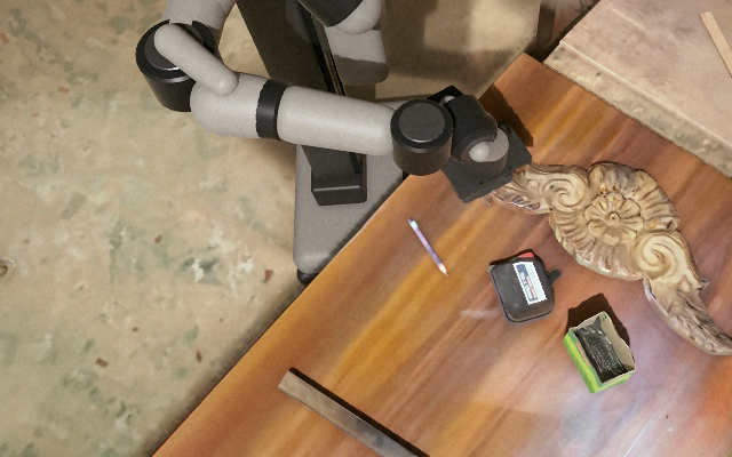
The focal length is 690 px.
- depth order the surface at x=358, y=59 vs the surface at x=619, y=118 - farther: the surface at x=358, y=59
- depth order the dark nails near x=586, y=334 vs the light wooden strip near x=725, y=54 - farther: the light wooden strip
- depth order the surface at x=715, y=106 vs the green nail box near x=596, y=383 - farther: the surface at x=715, y=106
- Distance (the light wooden strip near x=725, y=54, the dark nails near x=586, y=334): 52 cm
- Distance (the carved light wooden ornament near x=627, y=206, the surface at x=619, y=118): 15 cm
